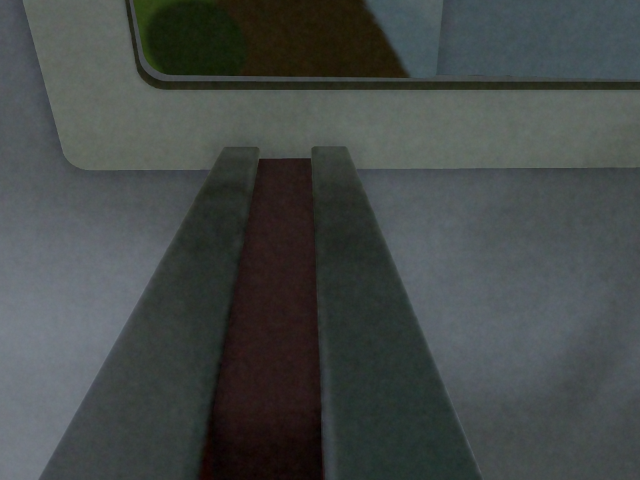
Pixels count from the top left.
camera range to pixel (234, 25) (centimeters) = 7.2
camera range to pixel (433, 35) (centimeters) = 7.1
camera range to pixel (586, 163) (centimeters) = 8.5
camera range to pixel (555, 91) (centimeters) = 7.8
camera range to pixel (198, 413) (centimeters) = 3.3
